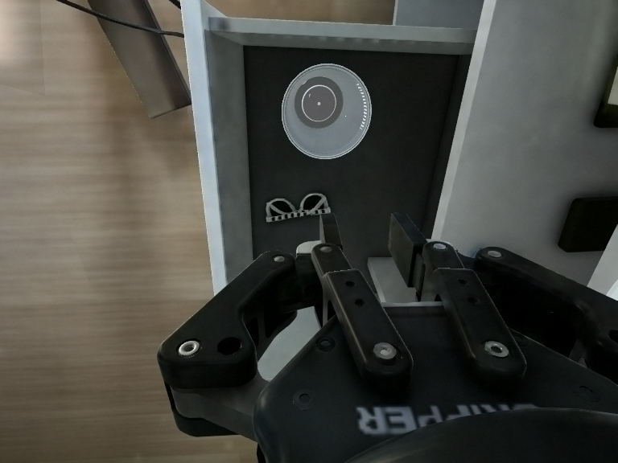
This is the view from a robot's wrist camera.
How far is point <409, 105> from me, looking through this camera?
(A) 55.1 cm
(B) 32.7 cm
A
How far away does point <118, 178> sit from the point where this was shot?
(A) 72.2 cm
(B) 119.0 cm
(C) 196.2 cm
A
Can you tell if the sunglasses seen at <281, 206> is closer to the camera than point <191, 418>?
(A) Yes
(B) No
B
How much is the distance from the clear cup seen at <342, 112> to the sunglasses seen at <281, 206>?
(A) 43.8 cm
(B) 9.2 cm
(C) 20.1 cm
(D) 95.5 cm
C
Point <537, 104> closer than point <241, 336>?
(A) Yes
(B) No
B
